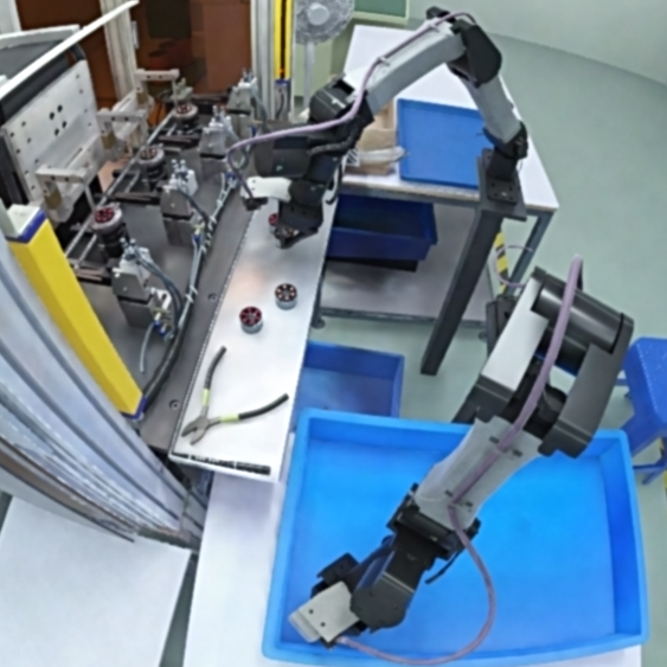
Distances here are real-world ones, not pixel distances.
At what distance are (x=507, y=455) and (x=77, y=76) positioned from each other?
0.892m

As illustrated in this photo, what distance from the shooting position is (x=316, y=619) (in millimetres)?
451

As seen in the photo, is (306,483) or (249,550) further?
(306,483)

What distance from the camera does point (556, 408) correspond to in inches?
11.04

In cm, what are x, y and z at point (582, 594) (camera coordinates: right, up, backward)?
(39.2, -44.2, -59.4)

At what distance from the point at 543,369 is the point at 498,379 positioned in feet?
0.109

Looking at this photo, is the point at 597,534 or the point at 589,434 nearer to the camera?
the point at 589,434

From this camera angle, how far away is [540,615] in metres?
0.581

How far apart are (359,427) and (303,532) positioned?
18.7 cm

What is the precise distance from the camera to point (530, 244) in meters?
1.275

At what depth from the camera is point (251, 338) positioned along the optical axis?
0.698 metres

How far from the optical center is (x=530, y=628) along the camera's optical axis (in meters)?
0.570

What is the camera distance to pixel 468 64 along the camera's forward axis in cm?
58.9

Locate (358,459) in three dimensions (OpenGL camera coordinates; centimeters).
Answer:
(3.9, -20.6, -73.3)

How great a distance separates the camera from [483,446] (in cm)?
32.5

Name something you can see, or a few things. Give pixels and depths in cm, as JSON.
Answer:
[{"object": "electric fan", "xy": [322, 4], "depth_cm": 126.7}, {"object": "black cable harness", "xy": [166, 361], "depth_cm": 62.5}]

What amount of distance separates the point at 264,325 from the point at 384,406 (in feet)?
2.956

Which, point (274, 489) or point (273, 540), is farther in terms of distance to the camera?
point (274, 489)
